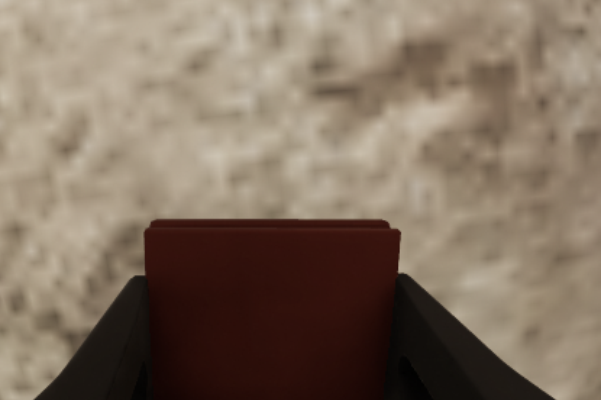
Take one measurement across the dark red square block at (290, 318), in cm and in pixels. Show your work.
True span ≈ 4.3 cm
Edge pixels: (149, 318), (392, 318)
Span in the image = 392 − 149 = 243 px
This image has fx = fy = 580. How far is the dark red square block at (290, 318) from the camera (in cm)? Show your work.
Distance from the camera = focal length × true span / span in the image = 580 × 4.3 / 243 = 10.3 cm
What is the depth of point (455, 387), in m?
0.072
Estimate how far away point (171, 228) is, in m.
0.098
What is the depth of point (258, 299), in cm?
9.9
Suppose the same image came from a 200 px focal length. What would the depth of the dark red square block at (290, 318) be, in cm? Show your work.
Distance from the camera = focal length × true span / span in the image = 200 × 4.3 / 243 = 3.5 cm
